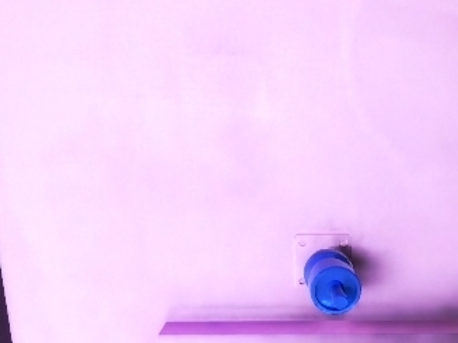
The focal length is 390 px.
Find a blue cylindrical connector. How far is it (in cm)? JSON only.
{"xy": [335, 287], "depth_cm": 9.3}
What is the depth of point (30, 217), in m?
0.118
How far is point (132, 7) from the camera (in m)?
0.107
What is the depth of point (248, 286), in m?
0.123
